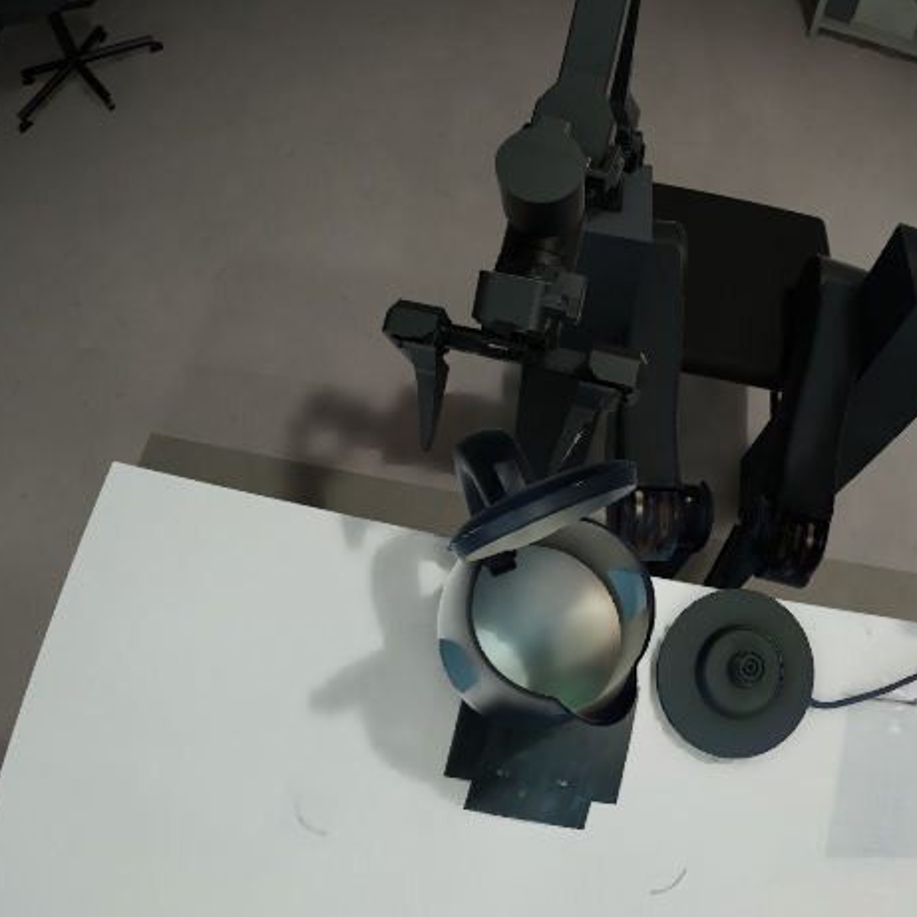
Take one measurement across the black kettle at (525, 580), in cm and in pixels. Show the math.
True span ≈ 13.7 cm
Edges: (449, 573), (654, 592)
Apparent span = sqrt((654 - 449)^2 + (592 - 573)^2) = 206 px
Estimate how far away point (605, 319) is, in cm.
92.6
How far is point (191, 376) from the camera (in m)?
1.691
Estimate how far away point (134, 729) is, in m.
0.601
